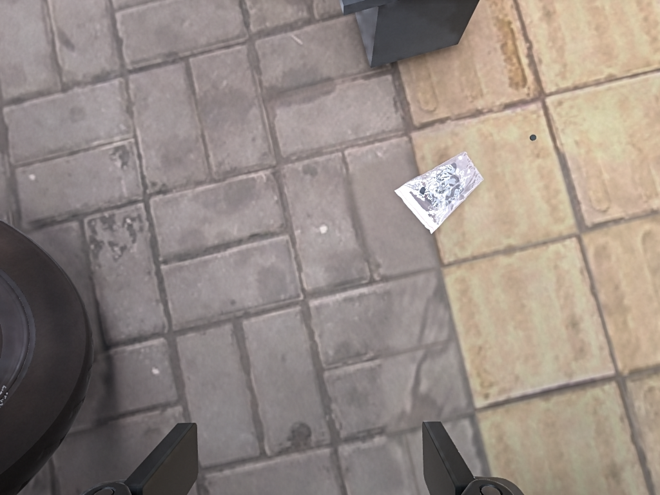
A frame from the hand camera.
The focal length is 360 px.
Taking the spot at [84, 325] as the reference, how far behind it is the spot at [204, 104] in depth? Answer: 72 millimeters more distance.
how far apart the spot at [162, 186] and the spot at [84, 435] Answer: About 372 millimeters, straight-line.
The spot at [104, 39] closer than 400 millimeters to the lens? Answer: No.
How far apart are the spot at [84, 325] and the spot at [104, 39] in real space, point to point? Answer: The distance is about 431 millimeters.
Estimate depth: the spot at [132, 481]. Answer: I'd estimate 102 millimeters.
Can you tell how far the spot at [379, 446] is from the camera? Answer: Maybe 495 millimeters.
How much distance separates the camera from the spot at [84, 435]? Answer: The spot at [84, 435] sits about 512 millimeters away.
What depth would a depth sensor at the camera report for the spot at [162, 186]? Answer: 534 millimeters or so.
